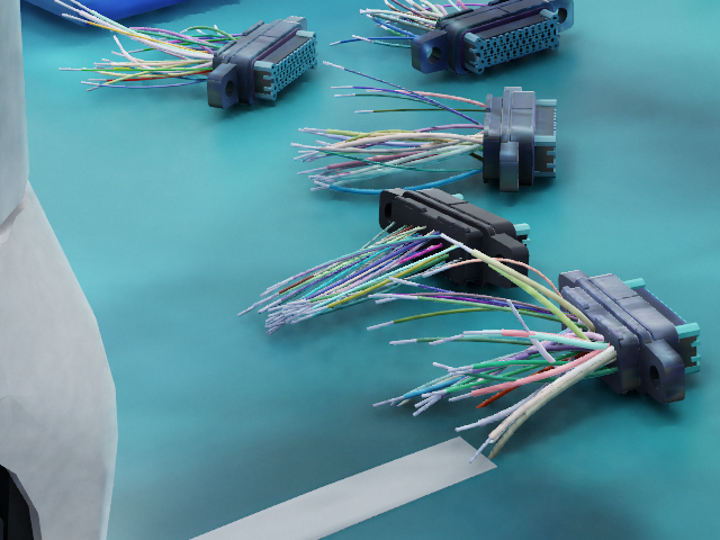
Seen from the camera, the electrical connector at [273, 65] lies at a depth of 123 centimetres.
The segment joining the black wired connector at [419, 221] and the electrical connector at [273, 65] has a length of 23 centimetres.
The range from the camera to point [138, 488] is 89 centimetres.
By my estimate, the black wired connector at [419, 221] is 102 centimetres from the camera.
The vector from point [651, 365] to point [138, 488] has a length of 18 centimetres.
Point [566, 324] is at a depth of 91 centimetres.
In camera coordinates, point [411, 365] has a depth of 96 centimetres.
